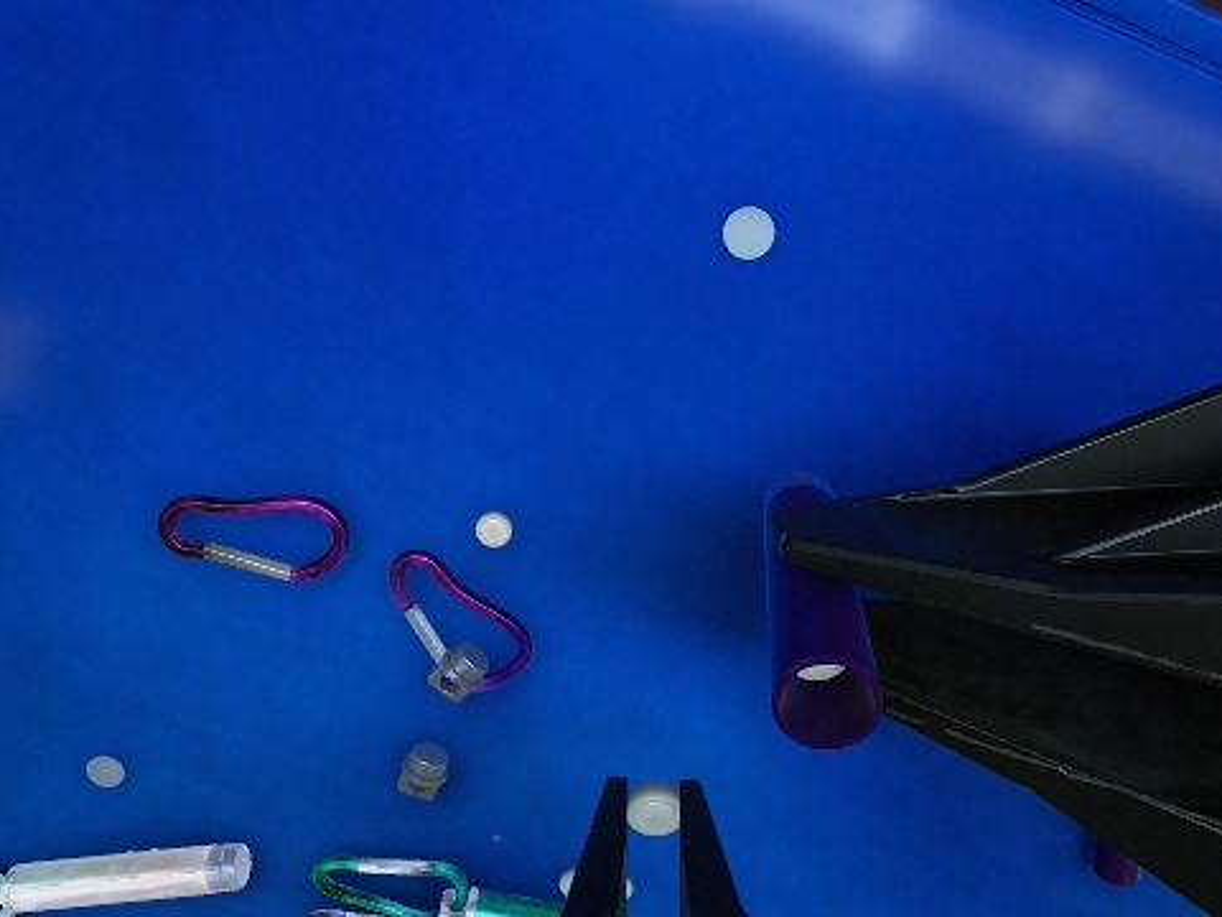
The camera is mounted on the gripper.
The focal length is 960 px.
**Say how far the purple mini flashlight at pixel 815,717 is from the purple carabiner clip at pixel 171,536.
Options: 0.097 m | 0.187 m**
0.187 m

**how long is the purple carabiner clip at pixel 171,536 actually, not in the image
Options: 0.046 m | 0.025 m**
0.046 m

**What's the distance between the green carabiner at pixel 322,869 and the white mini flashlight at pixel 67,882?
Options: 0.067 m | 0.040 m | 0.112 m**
0.067 m

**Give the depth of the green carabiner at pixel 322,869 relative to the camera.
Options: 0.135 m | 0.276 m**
0.276 m

